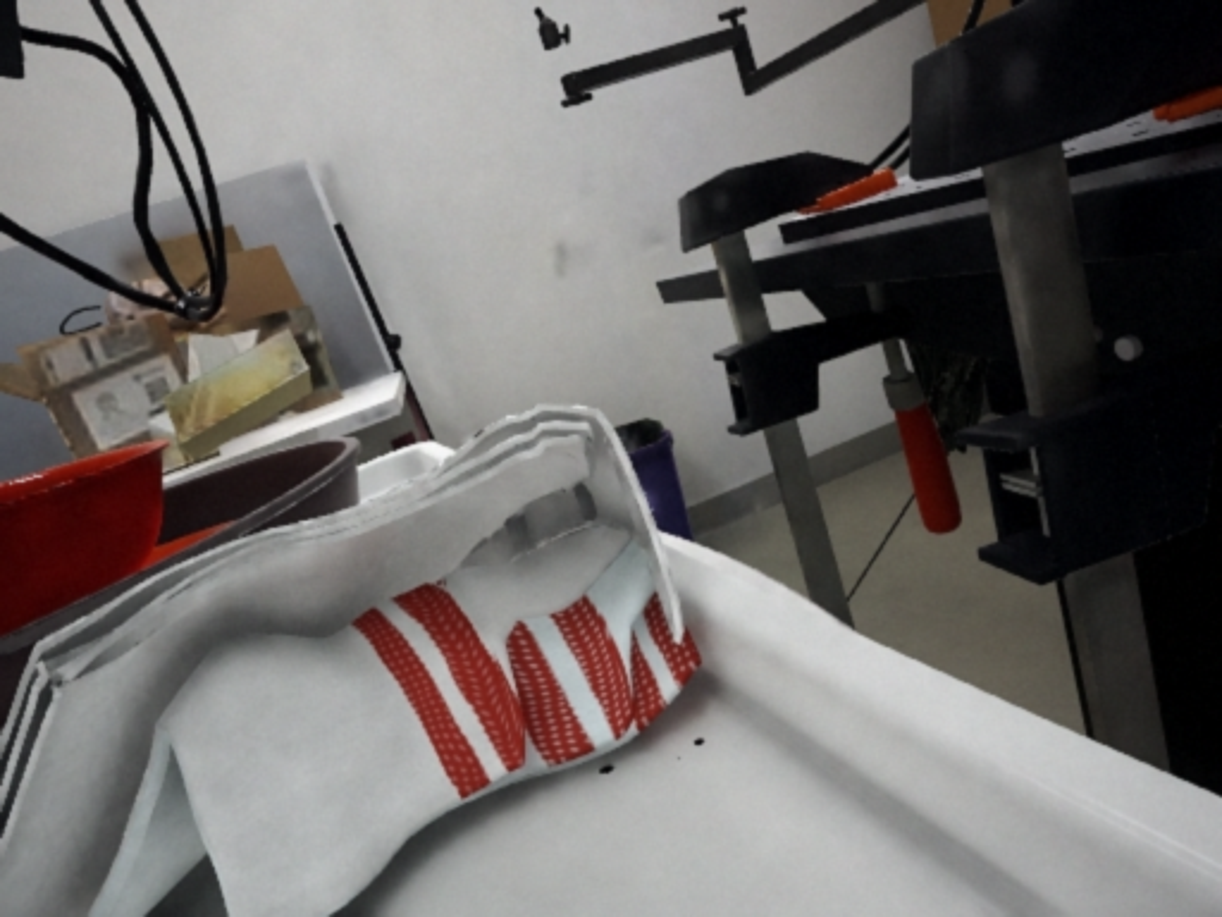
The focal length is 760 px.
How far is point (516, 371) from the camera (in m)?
2.006
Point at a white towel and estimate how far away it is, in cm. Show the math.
Position in the image: (328, 755)
Endpoints: (247, 537), (391, 858)
Span in pixels = √((391 − 247)² + (858 − 537)²) = 352 px
Actual span ≈ 7.2 cm
Depth = focal length × actual span ÷ span in pixels = 760 × 7.2 ÷ 352 = 15.5 cm
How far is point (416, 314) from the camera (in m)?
1.921
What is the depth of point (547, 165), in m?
1.939
